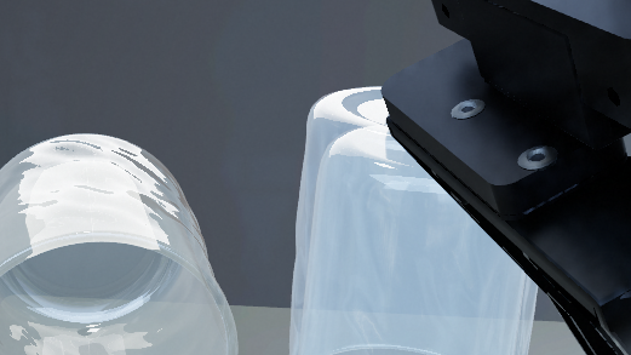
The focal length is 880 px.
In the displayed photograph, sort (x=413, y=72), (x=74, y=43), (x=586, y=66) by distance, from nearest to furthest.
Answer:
(x=586, y=66), (x=413, y=72), (x=74, y=43)

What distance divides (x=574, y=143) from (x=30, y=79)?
0.732 feet

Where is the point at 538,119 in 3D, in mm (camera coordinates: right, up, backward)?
(32, 8, -126)

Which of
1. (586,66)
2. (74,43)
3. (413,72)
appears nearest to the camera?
(586,66)

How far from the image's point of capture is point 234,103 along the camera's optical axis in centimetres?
30.1

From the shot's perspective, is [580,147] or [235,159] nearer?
[580,147]

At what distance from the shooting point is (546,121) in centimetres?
12.5

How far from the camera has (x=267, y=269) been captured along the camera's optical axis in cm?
31.5

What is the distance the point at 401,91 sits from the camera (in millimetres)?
149

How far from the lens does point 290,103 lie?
0.992 feet

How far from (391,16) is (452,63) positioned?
151mm

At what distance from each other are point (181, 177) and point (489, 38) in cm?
19.3

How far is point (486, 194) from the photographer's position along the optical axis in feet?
0.397

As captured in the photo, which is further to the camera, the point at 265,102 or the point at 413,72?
the point at 265,102

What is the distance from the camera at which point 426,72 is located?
0.152 meters

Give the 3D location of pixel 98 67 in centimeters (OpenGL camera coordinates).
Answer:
(-7.3, 3.7, -29.7)

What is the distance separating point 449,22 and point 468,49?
0.013 meters

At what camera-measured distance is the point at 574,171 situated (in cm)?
11.8

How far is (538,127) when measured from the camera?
12.4cm

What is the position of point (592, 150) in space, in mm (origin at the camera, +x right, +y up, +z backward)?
(37, 4, -117)

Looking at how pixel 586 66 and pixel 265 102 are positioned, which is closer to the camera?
pixel 586 66

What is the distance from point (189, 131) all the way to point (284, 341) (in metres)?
0.078

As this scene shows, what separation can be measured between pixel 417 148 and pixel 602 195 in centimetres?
3.7
